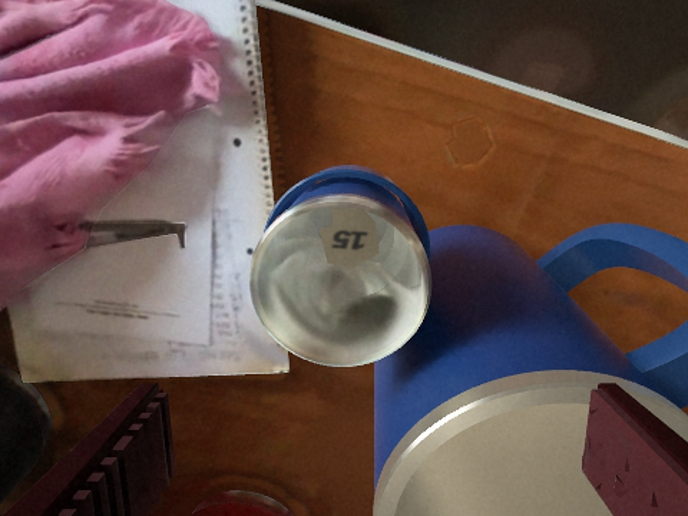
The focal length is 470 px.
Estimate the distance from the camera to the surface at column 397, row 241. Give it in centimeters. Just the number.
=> 23.5
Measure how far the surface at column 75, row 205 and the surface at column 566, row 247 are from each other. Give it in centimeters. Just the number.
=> 33.2
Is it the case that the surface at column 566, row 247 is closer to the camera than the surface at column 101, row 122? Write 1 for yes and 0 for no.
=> 1
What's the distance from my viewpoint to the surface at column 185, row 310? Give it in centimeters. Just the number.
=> 37.3
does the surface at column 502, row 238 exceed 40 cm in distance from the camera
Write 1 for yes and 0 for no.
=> 0
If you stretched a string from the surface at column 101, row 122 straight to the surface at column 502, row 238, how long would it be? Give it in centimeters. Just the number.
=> 27.9
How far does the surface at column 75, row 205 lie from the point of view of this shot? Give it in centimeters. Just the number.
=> 33.9
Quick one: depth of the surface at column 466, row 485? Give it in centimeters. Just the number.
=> 25.8
